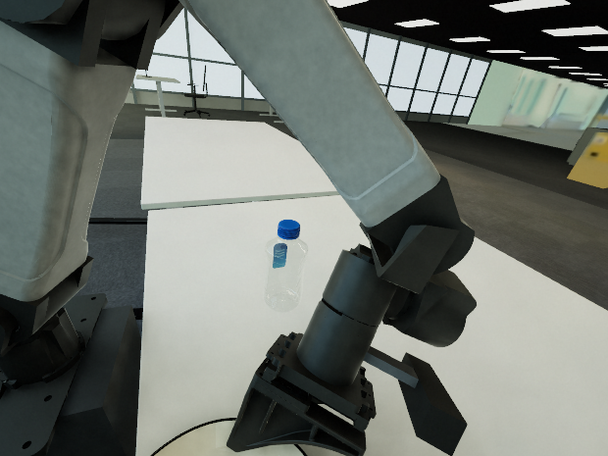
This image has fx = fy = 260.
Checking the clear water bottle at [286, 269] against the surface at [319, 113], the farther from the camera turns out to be the clear water bottle at [286, 269].
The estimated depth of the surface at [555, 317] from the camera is 0.483 m.
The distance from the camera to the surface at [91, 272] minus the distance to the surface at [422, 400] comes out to 1.289 m.
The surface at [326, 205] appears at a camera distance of 0.806 m.
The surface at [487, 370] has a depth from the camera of 0.371 m.
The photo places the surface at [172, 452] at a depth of 0.231 m.
